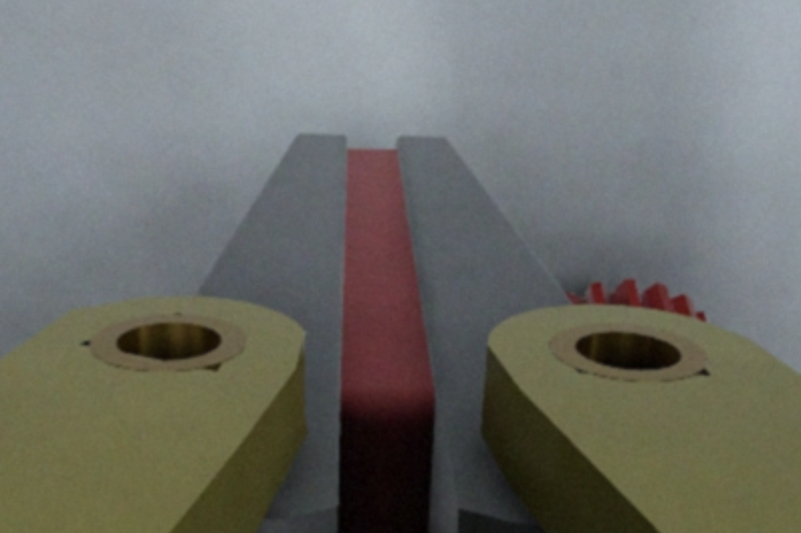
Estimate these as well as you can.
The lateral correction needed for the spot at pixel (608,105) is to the right.
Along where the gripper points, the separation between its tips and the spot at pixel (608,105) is two centimetres.
